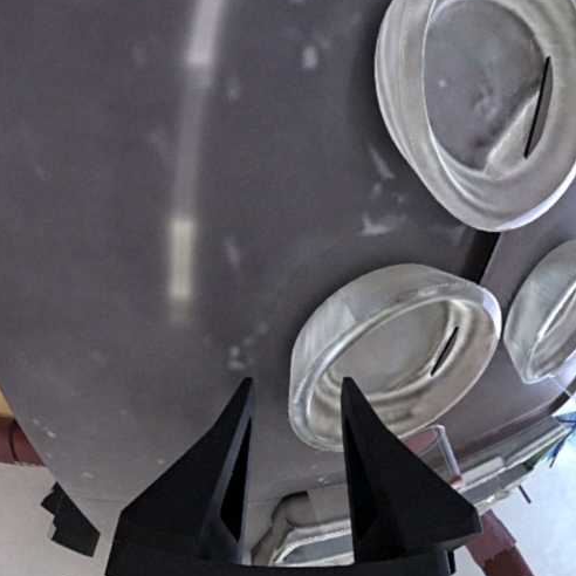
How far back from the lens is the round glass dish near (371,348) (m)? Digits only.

0.15

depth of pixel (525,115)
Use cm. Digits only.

10

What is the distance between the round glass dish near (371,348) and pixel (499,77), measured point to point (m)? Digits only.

0.13

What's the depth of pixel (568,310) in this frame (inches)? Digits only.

8

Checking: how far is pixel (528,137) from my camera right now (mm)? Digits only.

104

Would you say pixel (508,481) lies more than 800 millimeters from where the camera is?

nope

